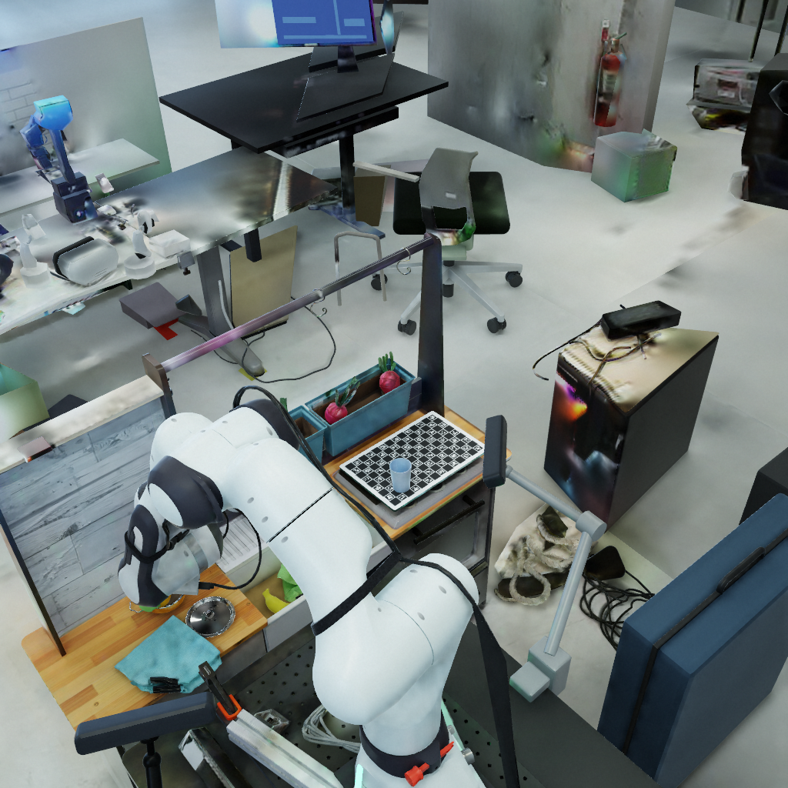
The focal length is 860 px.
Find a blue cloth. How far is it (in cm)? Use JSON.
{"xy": [170, 666], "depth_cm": 163.3}
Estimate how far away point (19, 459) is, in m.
1.42
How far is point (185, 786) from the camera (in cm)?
133.2
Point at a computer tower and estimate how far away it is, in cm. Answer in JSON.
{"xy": [605, 401], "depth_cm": 238.7}
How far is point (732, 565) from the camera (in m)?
1.75
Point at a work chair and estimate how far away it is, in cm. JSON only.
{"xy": [452, 204], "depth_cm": 309.8}
